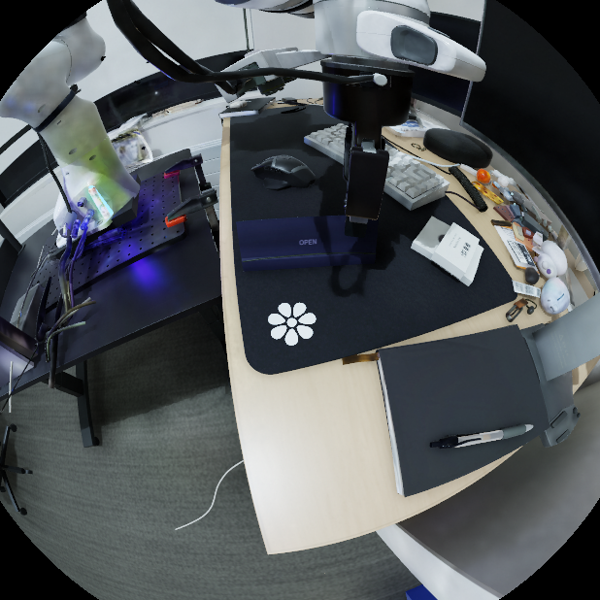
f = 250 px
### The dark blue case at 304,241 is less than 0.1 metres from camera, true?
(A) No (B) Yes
A

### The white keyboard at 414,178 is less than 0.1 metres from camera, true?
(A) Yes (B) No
B

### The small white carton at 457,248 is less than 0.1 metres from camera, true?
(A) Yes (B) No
B

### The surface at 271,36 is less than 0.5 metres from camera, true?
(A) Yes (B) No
B

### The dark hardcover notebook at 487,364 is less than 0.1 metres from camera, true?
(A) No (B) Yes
A

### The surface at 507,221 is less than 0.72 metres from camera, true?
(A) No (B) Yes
B

